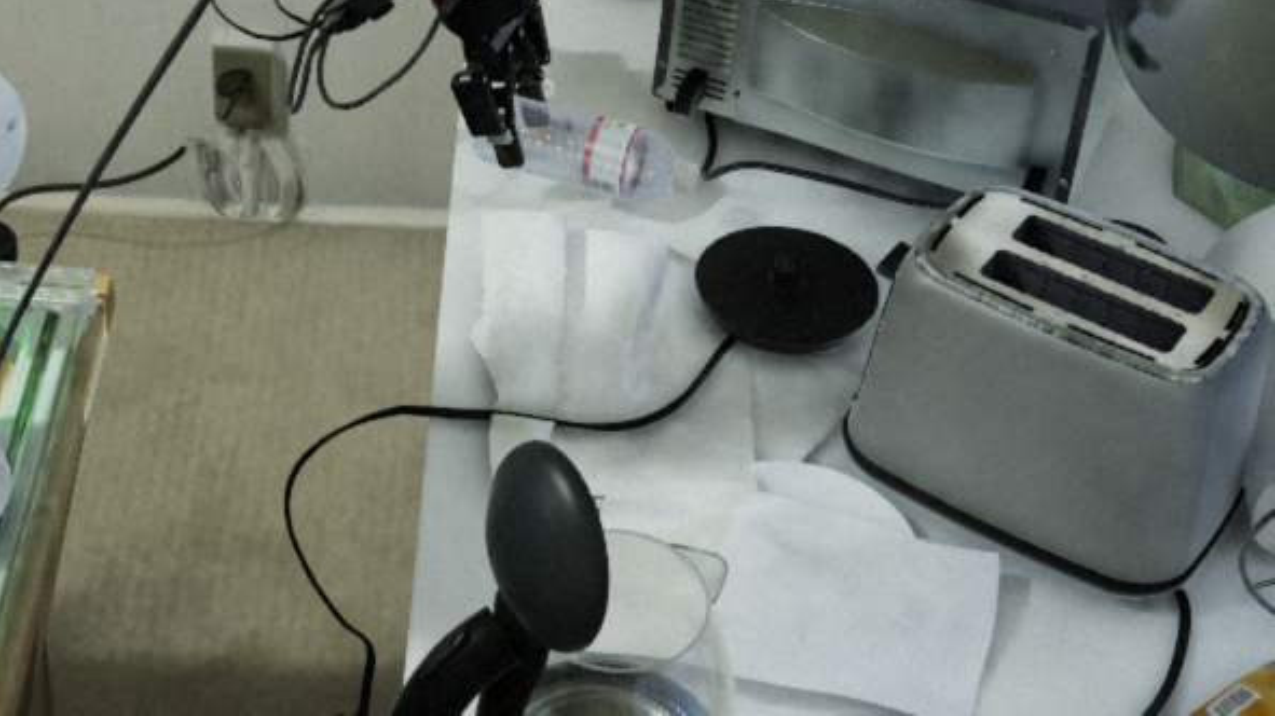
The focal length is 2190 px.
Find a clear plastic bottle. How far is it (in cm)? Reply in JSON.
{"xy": [566, 132], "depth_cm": 175.1}
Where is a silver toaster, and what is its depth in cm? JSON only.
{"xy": [1023, 328], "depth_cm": 140.9}
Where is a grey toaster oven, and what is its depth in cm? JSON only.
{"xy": [963, 72], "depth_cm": 171.2}
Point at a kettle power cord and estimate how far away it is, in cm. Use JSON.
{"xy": [365, 699], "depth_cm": 175.2}
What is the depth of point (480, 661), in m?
1.183
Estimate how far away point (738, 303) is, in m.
1.672
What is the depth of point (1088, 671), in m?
1.420
